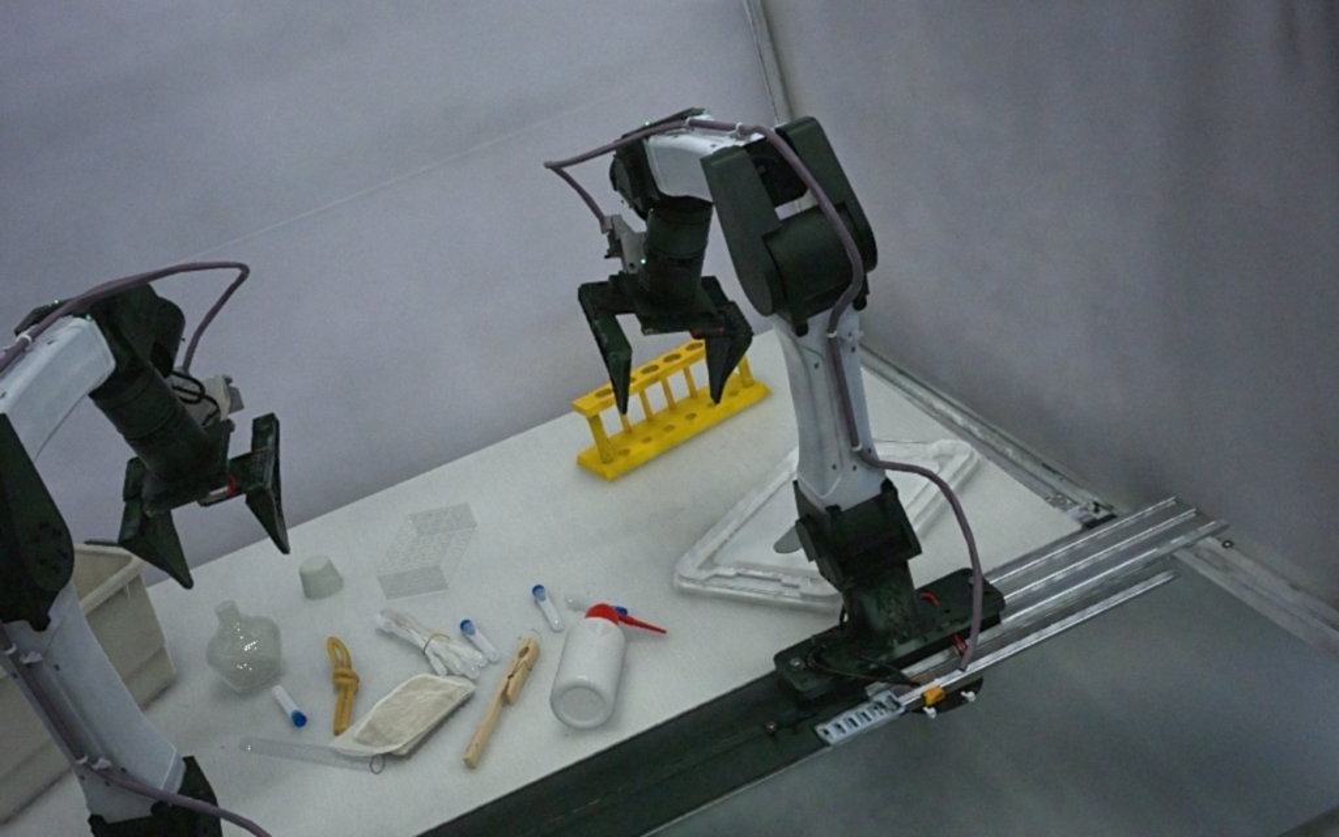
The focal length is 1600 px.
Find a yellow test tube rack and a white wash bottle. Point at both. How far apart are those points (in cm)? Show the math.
Yellow test tube rack: at (667, 427), depth ≈ 189.1 cm
White wash bottle: at (579, 675), depth ≈ 138.0 cm
Difference across the image ≈ 22.5 cm
Depth difference = 189.1 - 138.0 = 51.1 cm
Straight-line distance = √(difference across the image² + depth difference²) = √(22.5² + 51.1²) = 55.8 cm
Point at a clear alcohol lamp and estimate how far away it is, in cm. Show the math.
Pixel: (241, 654)
Edges: (236, 690), (254, 616)
Apparent size = √((254 - 236)² + (690 - 616)²) = 76 px
Physical size ≈ 7.7 cm
Depth = focal length × physical size / apparent size = 1600 × 7.7 / 76 = 162.1 cm
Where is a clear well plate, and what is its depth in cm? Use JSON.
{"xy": [421, 574], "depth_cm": 170.6}
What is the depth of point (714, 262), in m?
2.095
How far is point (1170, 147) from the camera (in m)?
1.256
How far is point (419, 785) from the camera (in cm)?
140.4
